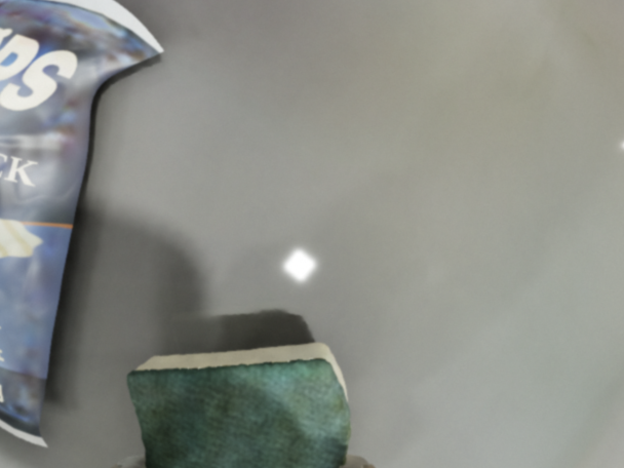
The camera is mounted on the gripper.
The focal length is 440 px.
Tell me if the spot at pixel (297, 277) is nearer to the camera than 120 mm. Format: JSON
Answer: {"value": false}
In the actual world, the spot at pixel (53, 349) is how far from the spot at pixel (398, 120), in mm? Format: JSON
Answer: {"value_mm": 196}
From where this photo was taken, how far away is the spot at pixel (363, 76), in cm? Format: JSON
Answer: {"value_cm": 19.5}
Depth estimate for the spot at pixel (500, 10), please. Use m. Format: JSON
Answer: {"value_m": 0.207}
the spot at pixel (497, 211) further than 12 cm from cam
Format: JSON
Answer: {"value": true}
